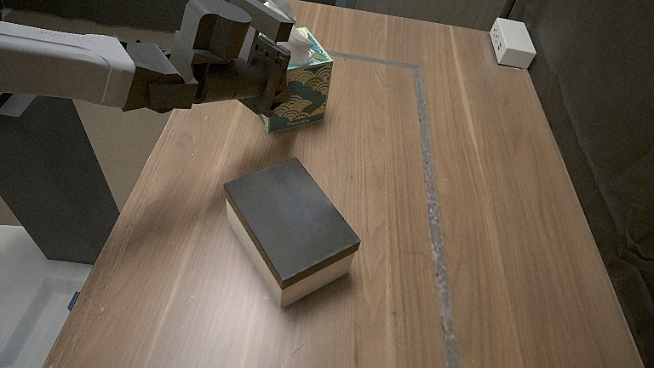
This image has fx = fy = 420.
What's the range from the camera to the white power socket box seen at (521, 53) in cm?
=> 96.7
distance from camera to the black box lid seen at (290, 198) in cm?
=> 56.2
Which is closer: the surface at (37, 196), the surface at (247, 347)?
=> surface at (247, 347)
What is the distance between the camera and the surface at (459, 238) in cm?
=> 65.6
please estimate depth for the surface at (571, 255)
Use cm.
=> 66.0
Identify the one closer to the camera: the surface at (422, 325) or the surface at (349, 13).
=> surface at (422, 325)
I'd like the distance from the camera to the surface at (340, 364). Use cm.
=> 51.2
